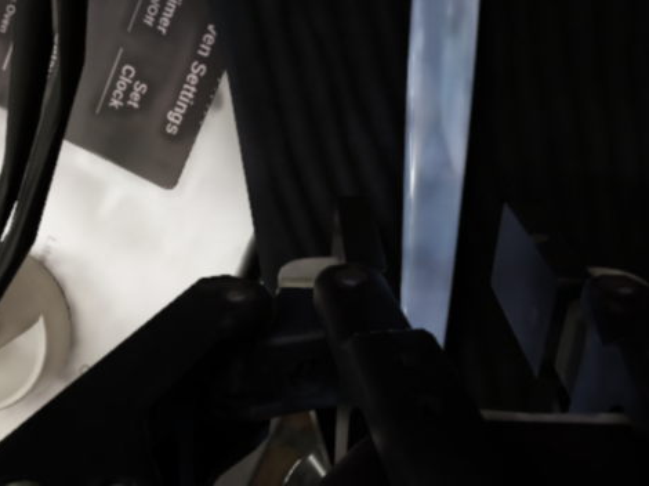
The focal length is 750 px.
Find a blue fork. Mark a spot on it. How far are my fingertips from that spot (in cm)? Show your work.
Where the fingertips would meet: pixel (431, 239), depth ~ 16.8 cm
Blue fork: pixel (448, 46), depth ~ 17.4 cm
Forward = object depth - fingertip depth = 17.4 - 16.8 = 0.6 cm
Right of the fingertips ~ 0.5 cm
Down from the fingertips ~ -4.5 cm
Straight-line distance = sqrt(forward**2 + right**2 + down**2) = sqrt(0.6**2 + 0.5**2 + (-4.5)**2) = 4.6 cm
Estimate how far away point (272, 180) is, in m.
0.189
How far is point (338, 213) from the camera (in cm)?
15.2
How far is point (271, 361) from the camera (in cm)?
11.6
